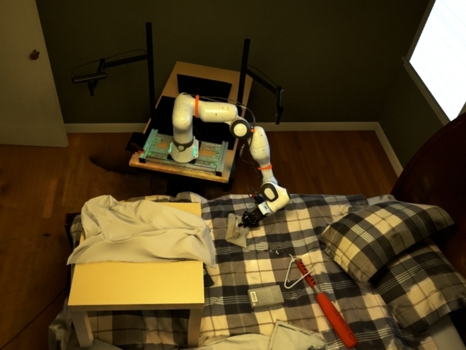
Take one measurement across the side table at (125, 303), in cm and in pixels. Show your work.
True span ≈ 54.9 cm
Endpoints: (67, 303), (204, 303)
Span in the image = 204 − 67 = 137 px
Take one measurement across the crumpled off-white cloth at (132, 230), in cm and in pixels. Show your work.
True span ≈ 57.1 cm
Endpoints: (84, 230), (210, 232)
Span in the image = √((210 − 84)² + (232 − 230)²) = 126 px
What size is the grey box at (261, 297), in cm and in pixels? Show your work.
True span ≈ 18.0 cm
Endpoints: (249, 299), (282, 294)
Span in the image = √((282 − 249)² + (299 − 294)²) = 33 px
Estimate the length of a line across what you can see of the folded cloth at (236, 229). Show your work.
True span ≈ 12.3 cm
Endpoints: (227, 228), (247, 232)
Span in the image = √((247 − 227)² + (232 − 228)²) = 20 px
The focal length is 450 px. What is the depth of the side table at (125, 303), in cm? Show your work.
Distance = focal length × true span / span in the image = 450 × 54.9 / 137 = 180.3 cm
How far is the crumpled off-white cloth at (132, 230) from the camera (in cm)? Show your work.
Distance = focal length × true span / span in the image = 450 × 57.1 / 126 = 203.9 cm
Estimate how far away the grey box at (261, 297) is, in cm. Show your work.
Distance = focal length × true span / span in the image = 450 × 18.0 / 33 = 245.5 cm
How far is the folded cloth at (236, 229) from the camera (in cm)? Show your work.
Distance = focal length × true span / span in the image = 450 × 12.3 / 20 = 276.8 cm
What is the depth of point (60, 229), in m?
3.309
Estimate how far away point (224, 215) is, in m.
2.737
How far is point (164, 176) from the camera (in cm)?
272.5
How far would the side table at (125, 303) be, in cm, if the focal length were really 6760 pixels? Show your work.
Distance = focal length × true span / span in the image = 6760 × 54.9 / 137 = 2708.9 cm
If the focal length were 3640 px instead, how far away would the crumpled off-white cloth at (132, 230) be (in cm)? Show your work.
Distance = focal length × true span / span in the image = 3640 × 57.1 / 126 = 1649.6 cm
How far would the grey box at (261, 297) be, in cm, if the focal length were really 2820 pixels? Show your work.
Distance = focal length × true span / span in the image = 2820 × 18.0 / 33 = 1538.2 cm
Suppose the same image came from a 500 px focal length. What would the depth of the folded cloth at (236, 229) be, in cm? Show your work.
Distance = focal length × true span / span in the image = 500 × 12.3 / 20 = 307.5 cm
